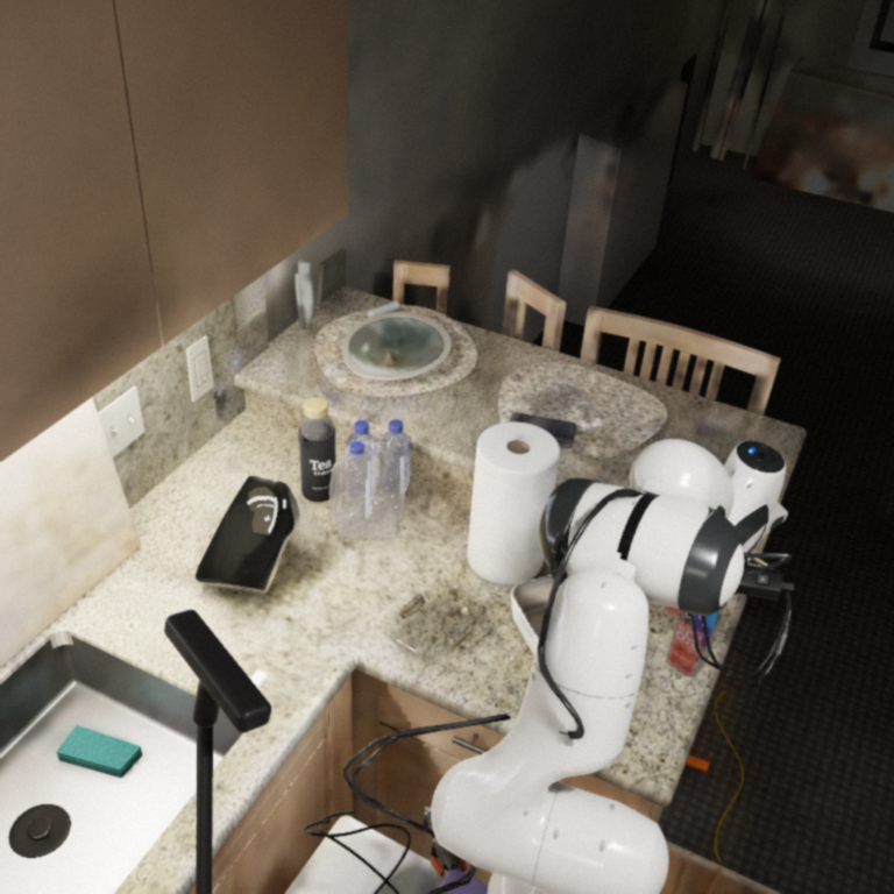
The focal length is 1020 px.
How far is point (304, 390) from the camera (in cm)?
220.1
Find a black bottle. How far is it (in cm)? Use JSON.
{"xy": [317, 469], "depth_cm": 202.7}
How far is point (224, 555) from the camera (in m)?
1.82
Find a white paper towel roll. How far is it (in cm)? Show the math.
Pixel: (509, 489)
Endpoints: (501, 584), (521, 422)
Size in the image = sqrt((521 - 501)^2 + (584 - 422)^2) = 163 px
Actual size: about 31.2 cm
Distance from the camera = focal length * actual size / size in the image = 1020 * 31.2 / 163 = 195.2 cm
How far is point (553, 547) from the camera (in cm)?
106.5
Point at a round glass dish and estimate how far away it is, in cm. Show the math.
Pixel: (403, 336)
Endpoints: (342, 346), (451, 346)
Size in the image = 451 - 342 = 109 px
Actual size: about 24.8 cm
Distance from the camera = focal length * actual size / size in the image = 1020 * 24.8 / 109 = 232.1 cm
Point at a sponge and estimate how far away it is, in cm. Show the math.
Pixel: (103, 750)
Endpoints: (64, 741), (133, 764)
Size in the image = sqrt((133 - 64)^2 + (764 - 741)^2) = 73 px
Actual size: about 12.8 cm
Distance from the camera = focal length * actual size / size in the image = 1020 * 12.8 / 73 = 178.8 cm
